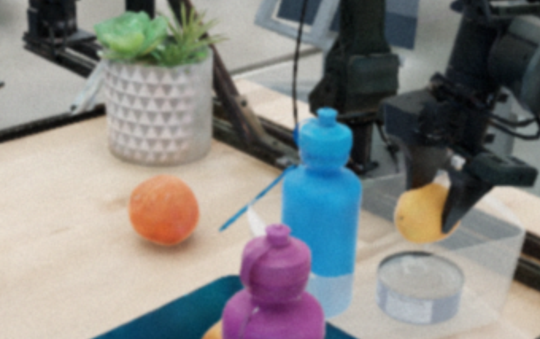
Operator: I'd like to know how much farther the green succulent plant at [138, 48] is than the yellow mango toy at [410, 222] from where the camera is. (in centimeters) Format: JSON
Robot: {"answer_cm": 28}
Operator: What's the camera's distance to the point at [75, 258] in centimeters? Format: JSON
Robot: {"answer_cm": 98}
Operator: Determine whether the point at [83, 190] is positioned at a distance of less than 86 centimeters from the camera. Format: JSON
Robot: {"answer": false}
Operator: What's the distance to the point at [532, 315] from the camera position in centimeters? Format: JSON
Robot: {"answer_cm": 91}
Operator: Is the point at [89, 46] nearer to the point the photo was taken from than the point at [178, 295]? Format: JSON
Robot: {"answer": false}
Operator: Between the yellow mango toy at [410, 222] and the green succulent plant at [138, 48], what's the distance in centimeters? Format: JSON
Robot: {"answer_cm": 44}
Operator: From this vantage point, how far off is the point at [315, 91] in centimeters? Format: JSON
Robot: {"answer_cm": 111}
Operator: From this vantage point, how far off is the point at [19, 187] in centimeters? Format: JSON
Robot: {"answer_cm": 112}
